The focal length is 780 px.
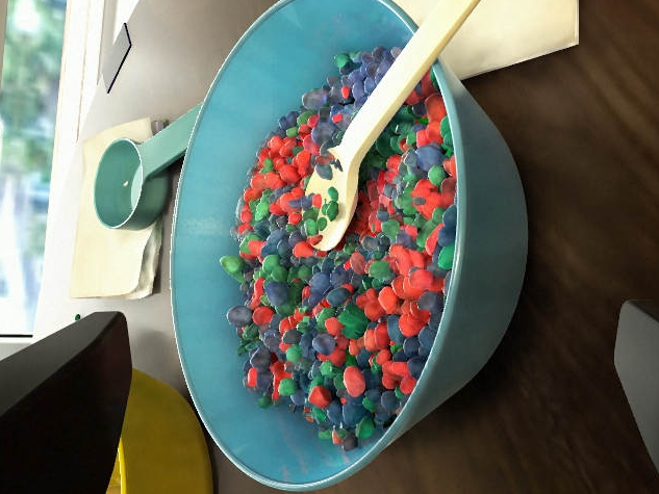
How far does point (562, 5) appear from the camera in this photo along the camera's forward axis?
0.264 m

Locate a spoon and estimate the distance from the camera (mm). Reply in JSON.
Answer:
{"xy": [416, 59], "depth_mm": 218}

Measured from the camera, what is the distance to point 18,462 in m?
0.074

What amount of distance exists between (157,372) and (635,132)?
0.349m

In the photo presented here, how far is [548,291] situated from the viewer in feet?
0.861

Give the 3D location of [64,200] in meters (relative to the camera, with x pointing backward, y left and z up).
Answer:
(-0.676, 0.230, 0.041)

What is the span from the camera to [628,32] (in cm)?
24.6

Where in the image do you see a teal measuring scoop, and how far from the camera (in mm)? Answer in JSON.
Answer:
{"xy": [133, 196], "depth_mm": 529}

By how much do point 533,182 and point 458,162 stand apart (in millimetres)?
74

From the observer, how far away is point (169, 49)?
52.6 centimetres

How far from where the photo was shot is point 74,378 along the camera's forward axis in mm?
86

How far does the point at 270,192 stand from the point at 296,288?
0.054m

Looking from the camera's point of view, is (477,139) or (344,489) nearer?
(477,139)

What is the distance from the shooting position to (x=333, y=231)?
30.3cm

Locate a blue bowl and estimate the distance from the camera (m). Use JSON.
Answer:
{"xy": [292, 65], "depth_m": 0.314}

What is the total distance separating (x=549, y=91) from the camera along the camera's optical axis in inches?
10.60

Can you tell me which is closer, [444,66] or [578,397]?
[444,66]

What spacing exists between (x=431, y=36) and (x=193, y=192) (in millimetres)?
163

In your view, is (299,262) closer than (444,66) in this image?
No

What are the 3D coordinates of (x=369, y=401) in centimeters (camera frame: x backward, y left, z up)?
(-25.9, -1.3, -5.2)
